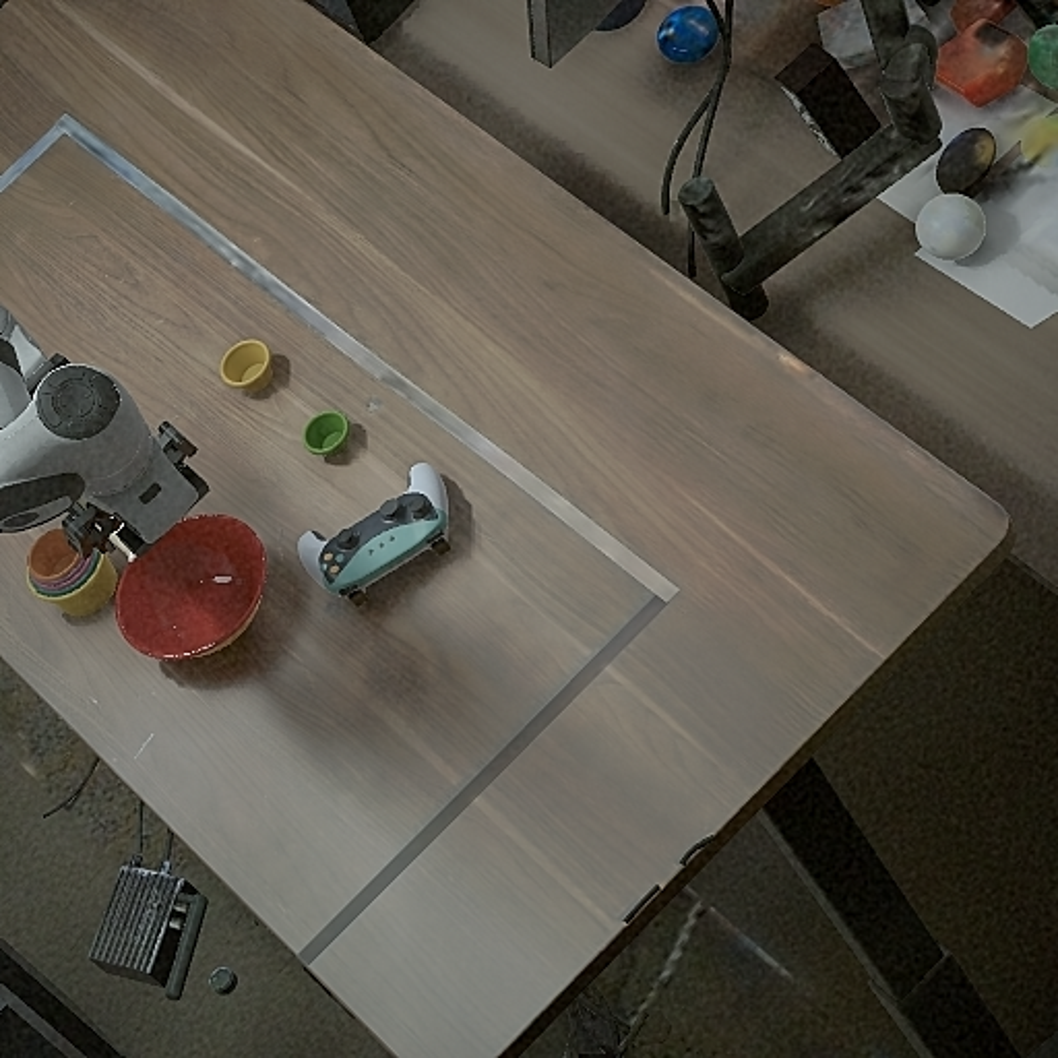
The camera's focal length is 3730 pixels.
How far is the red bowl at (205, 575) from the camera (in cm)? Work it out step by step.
Real size ≈ 16.2 cm
Edge pixels: (130, 644), (258, 537)
Size in pixels = sqrt((258 - 130)^2 + (644 - 537)^2) = 167 px
Distance = focal length * real size / size in pixels = 3730 * 16.2 / 167 = 361.8 cm
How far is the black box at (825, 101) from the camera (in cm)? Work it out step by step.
Real size ≈ 6.2 cm
Edge pixels: (803, 117), (853, 82)
Size in pixels = sqrt((853 - 803)^2 + (117 - 82)^2) = 61 px
Distance = focal length * real size / size in pixels = 3730 * 6.2 / 61 = 379.1 cm
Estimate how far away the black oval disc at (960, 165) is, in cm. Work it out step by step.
Real size ≈ 7.7 cm
Edge pixels: (939, 187), (991, 135)
Size in pixels = sqrt((991 - 939)^2 + (187 - 135)^2) = 74 px
Distance = focal length * real size / size in pixels = 3730 * 7.7 / 74 = 388.1 cm
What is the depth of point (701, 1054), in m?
4.246
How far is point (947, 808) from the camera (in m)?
4.292
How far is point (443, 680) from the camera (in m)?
3.527
